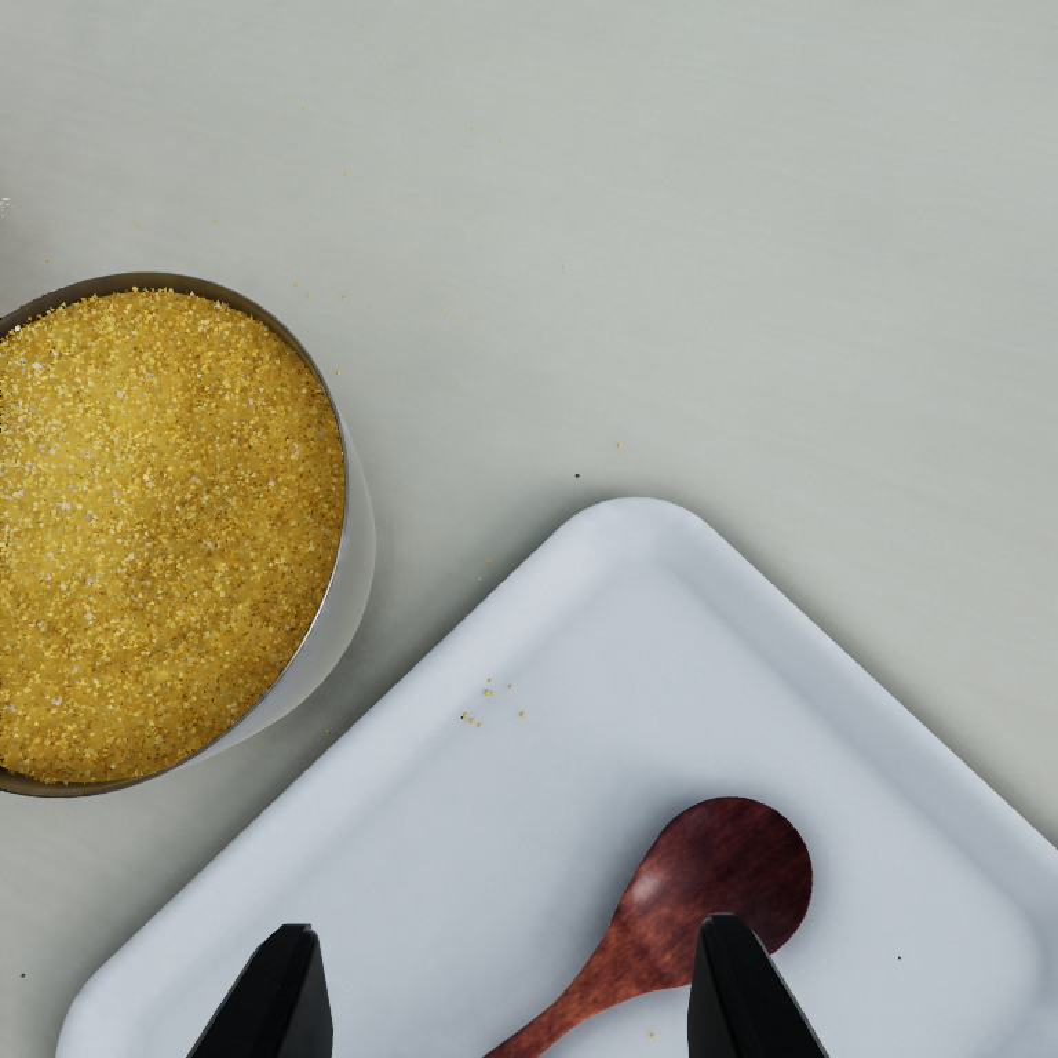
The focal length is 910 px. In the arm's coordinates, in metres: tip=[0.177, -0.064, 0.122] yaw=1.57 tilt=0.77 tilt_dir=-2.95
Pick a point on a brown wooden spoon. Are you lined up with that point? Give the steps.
Brown wooden spoon: pixel (693, 871)
Where the gripper would land if lowered vertically: (628, 848)
Error right in the picture ≈ 0.018 m
Error up in the picture ≈ -0.005 m
Picture right, in the arm's axes = (cos(yaw), sin(yaw)) = (cos(1.57), sin(1.57)) = (0.001, 1.000)
Picture up, in the arm's axes = (-sin(yaw), cos(yaw)) = (-1.000, 0.001)
Move = error right × picture right + error up × picture up = 0.018 × (0.001, 1.000) + (-0.005) × (-1.000, 0.001) = (0.005, 0.018) m
Goal = tip + move = (0.177, -0.064) + (0.005, 0.018) = (0.182, -0.046) m
Distance to move = √(0.005² + 0.018²) = 0.019 m
Lined up (within 0.02 m)? 0.019 < 0.02, so yes
